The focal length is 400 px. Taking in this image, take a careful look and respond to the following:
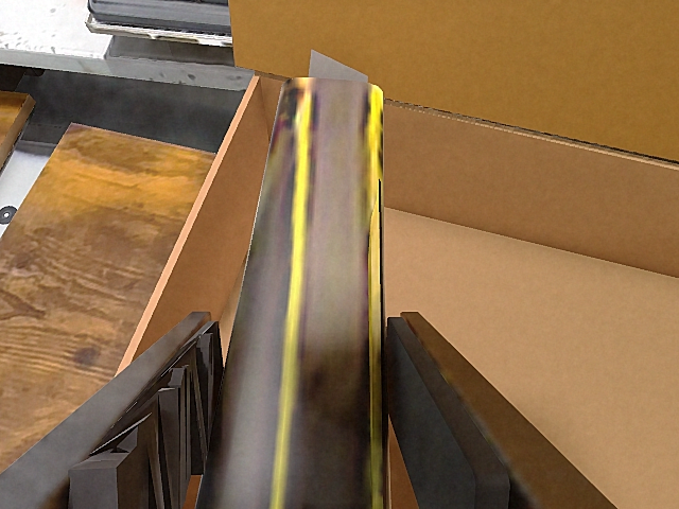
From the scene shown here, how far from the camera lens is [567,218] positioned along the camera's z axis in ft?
0.695

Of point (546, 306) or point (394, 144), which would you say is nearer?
point (394, 144)

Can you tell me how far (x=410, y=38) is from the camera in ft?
0.488

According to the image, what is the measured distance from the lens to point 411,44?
0.150 m

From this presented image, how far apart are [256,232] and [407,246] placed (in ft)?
0.538

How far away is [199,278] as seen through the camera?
0.170m

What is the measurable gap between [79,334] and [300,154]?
0.195 metres

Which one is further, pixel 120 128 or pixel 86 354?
pixel 120 128

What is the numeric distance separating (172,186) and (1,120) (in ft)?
0.974

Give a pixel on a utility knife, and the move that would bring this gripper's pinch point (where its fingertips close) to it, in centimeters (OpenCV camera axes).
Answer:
(313, 404), offset (0.3, 0.4, -1.4)

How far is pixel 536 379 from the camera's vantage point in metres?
0.212

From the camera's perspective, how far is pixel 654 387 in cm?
21.3

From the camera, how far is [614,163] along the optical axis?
0.172 meters

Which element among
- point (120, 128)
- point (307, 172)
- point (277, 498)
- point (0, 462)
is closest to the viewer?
point (277, 498)

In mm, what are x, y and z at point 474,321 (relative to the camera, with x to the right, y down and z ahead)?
(73, 36, 222)

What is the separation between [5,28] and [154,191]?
21.3 cm

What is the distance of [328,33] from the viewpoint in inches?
6.05

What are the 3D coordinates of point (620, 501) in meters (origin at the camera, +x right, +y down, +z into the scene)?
(0.128, 0.113, 0.192)
